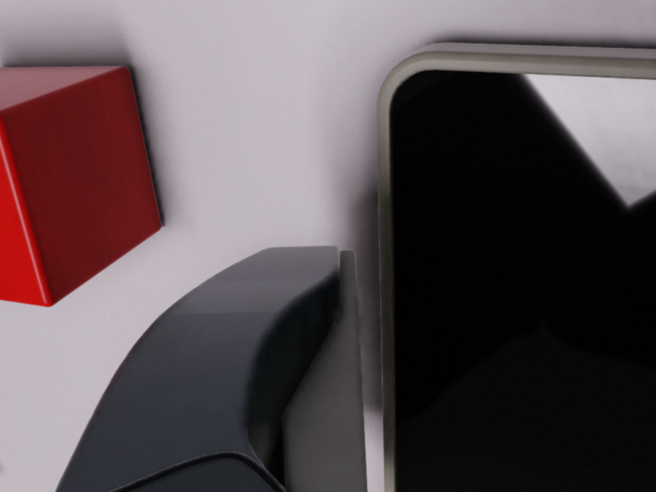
1. Tell me the distance from the camera to the spot at (382, 1). Report lengths in cm. A rough figure will do. Digits only.
14
2. Estimate depth: the spot at (552, 333). Report lengths in cm. A rough figure will do. Digits only.
14
3. Give me the depth of the spot at (141, 353). Report lengths in cm. A rough figure will do. Digits only.
9
4. Estimate how far the spot at (297, 80) lies from the spot at (622, 120) in the physical scene. Report lengths in cm. A rough figure will do. Digits only.
6
5. closer one? the spot at (622, 120) / the spot at (297, 80)
spot at (622, 120)
6. What is the depth value of the spot at (363, 181) in cm? A rough figure will do. Digits only.
16
